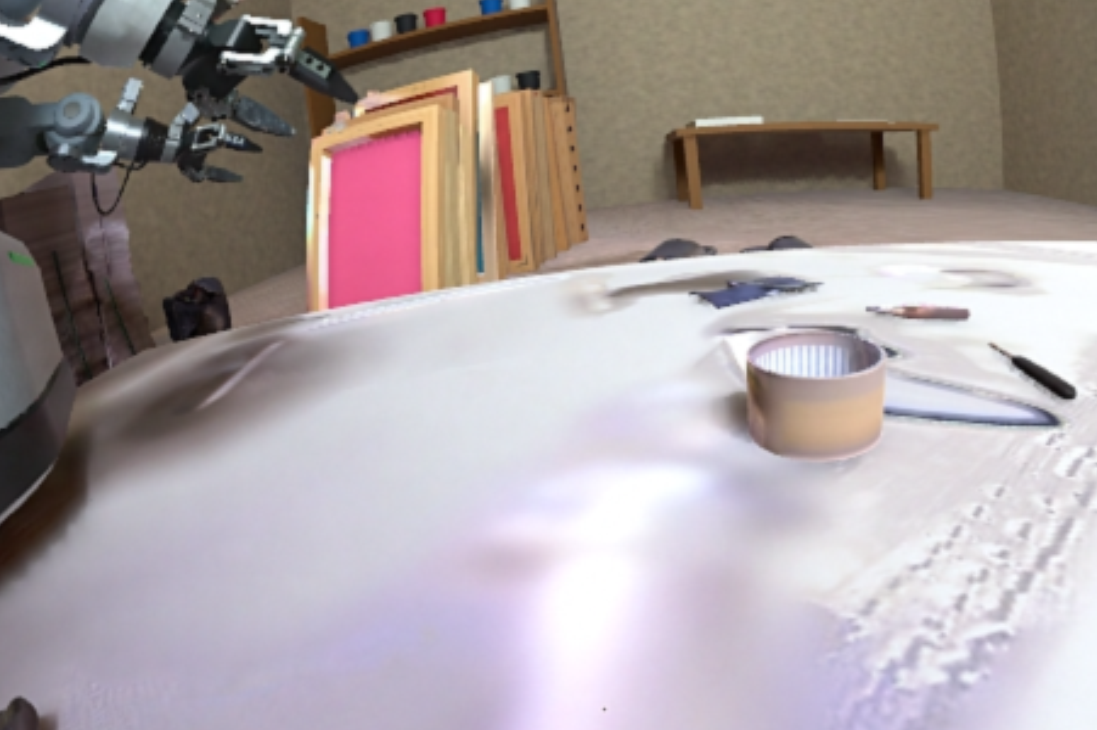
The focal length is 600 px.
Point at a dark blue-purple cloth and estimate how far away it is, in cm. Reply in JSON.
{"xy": [745, 290], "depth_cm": 65.5}
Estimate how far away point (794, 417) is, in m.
0.312
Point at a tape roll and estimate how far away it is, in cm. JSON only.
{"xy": [803, 395], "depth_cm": 30.4}
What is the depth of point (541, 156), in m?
1.486
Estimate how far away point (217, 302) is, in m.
1.115
